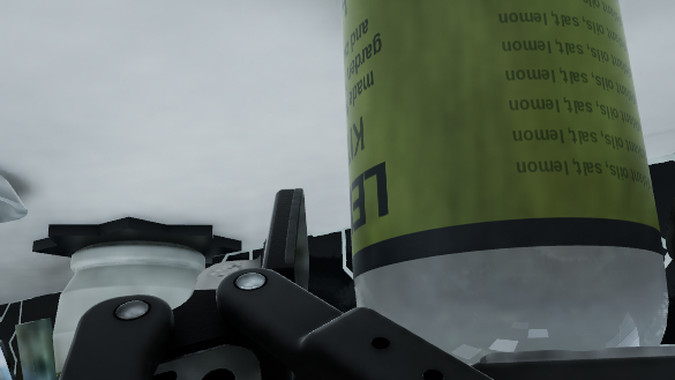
the black star-shaped slab @ (x=68, y=238) or point (x=475, y=241) in front = point (x=475, y=241)
nearer the camera, point (x=280, y=64) or point (x=594, y=374) = point (x=594, y=374)
point (x=372, y=36) depth (from camera) (m) = 0.15
camera-nearest of point (x=644, y=71) and point (x=515, y=255) = point (x=515, y=255)
point (x=200, y=288) depth (from camera) (m) = 0.12
point-to-point distance the black star-shaped slab @ (x=68, y=238)–point (x=280, y=64) (m) = 0.30
